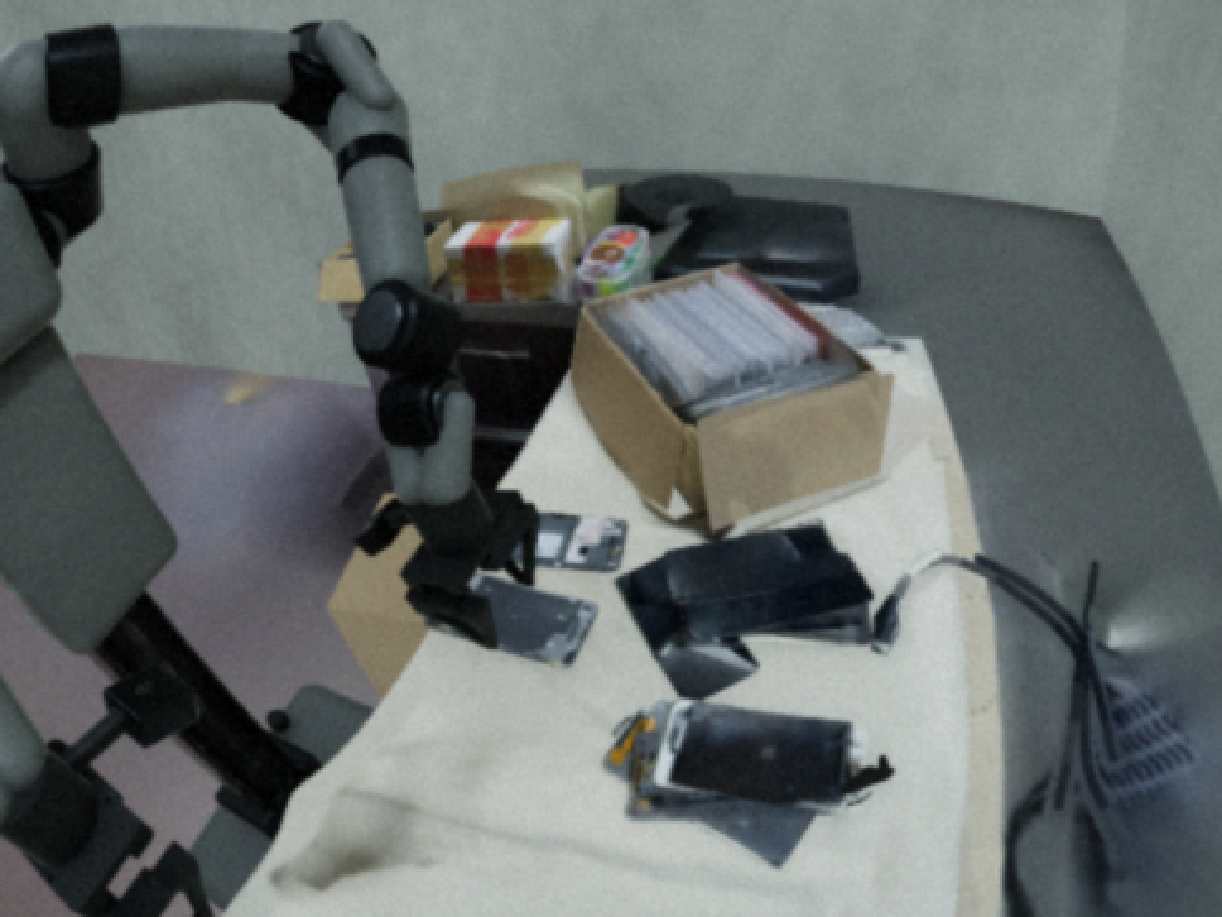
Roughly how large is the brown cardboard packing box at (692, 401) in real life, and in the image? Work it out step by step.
Actual size: about 28.6 cm
Edge pixels: (600, 434), (850, 347)
Size in the image = sqrt((850 - 600)^2 + (434 - 347)^2) = 265 px
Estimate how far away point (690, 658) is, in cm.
57.8
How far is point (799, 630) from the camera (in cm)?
57.6
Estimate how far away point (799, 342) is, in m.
0.734
